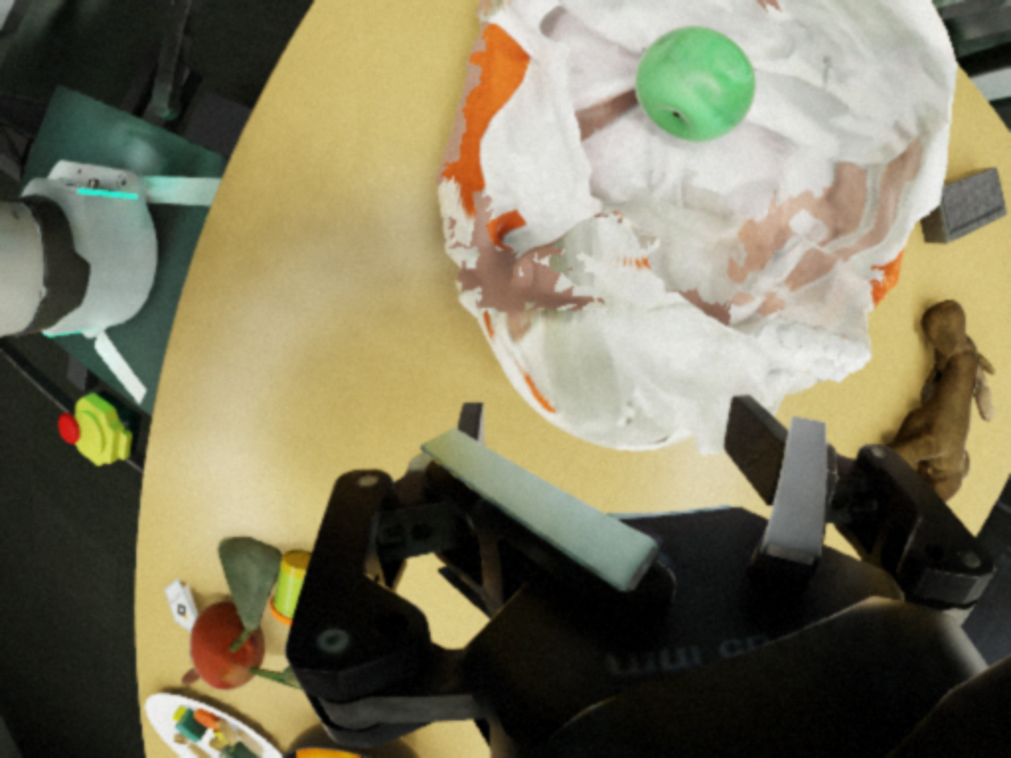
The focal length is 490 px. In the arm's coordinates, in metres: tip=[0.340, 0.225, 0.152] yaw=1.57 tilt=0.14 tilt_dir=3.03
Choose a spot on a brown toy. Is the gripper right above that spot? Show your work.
Brown toy: at (931, 429)
Going straight down, the gripper lands at: (581, 375)
Offset right in the picture ≈ 0.339 m
Offset up in the picture ≈ -0.075 m
Picture right, in the arm's axes = (cos(yaw), sin(yaw)) = (cos(1.57), sin(1.57)) = (0.001, 1.000)
Picture up, in the arm's axes = (-sin(yaw), cos(yaw)) = (-1.000, 0.001)
Move = offset right × picture right + offset up × picture up = 0.339 × (0.001, 1.000) + (-0.075) × (-1.000, 0.001) = (0.075, 0.339) m
New position = tip + move = (0.340, 0.225) + (0.075, 0.339) = (0.415, 0.564) m
Distance to move = √(0.075² + 0.339²) = 0.347 m
Lined up (within 0.02 m)? 0.347 ≥ 0.02, so no
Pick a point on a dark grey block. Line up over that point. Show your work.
Dark grey block: at (970, 192)
Going straight down, the gripper lands at: (581, 375)
Offset right in the picture ≈ 0.393 m
Offset up in the picture ≈ 0.141 m
Picture right, in the arm's axes = (cos(yaw), sin(yaw)) = (cos(1.57), sin(1.57)) = (0.001, 1.000)
Picture up, in the arm's axes = (-sin(yaw), cos(yaw)) = (-1.000, 0.001)
Move = offset right × picture right + offset up × picture up = 0.393 × (0.001, 1.000) + 0.141 × (-1.000, 0.001) = (-0.141, 0.393) m
New position = tip + move = (0.340, 0.225) + (-0.141, 0.393) = (0.199, 0.618) m
Distance to move = √((-0.141)² + 0.393²) = 0.418 m
Lined up already (within 0.02 m)? 0.418 ≥ 0.02, so no
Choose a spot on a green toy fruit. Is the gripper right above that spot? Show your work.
Green toy fruit: at (672, 85)
Going straight down, the gripper lands at: (581, 375)
Offset right in the picture ≈ 0.065 m
Offset up in the picture ≈ 0.157 m
Picture right, in the arm's axes = (cos(yaw), sin(yaw)) = (cos(1.57), sin(1.57)) = (0.001, 1.000)
Picture up, in the arm's axes = (-sin(yaw), cos(yaw)) = (-1.000, 0.001)
Move = offset right × picture right + offset up × picture up = 0.065 × (0.001, 1.000) + 0.157 × (-1.000, 0.001) = (-0.157, 0.065) m
New position = tip + move = (0.340, 0.225) + (-0.157, 0.065) = (0.183, 0.290) m
Distance to move = √((-0.157)² + 0.065²) = 0.170 m
Lined up (within 0.02 m)? 0.170 ≥ 0.02, so no
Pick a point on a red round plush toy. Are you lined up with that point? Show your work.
Red round plush toy: at (249, 585)
Going straight down, the gripper lands at: (581, 375)
Offset right in the picture ≈ -0.263 m
Offset up in the picture ≈ -0.200 m
Picture right, in the arm's axes = (cos(yaw), sin(yaw)) = (cos(1.57), sin(1.57)) = (0.001, 1.000)
Picture up, in the arm's axes = (-sin(yaw), cos(yaw)) = (-1.000, 0.001)
Move = offset right × picture right + offset up × picture up = -0.263 × (0.001, 1.000) + (-0.200) × (-1.000, 0.001) = (0.200, -0.263) m
New position = tip + move = (0.340, 0.225) + (0.200, -0.263) = (0.540, -0.038) m
Distance to move = √(0.200² + (-0.263)²) = 0.330 m
Lined up (within 0.02 m)? 0.330 ≥ 0.02, so no
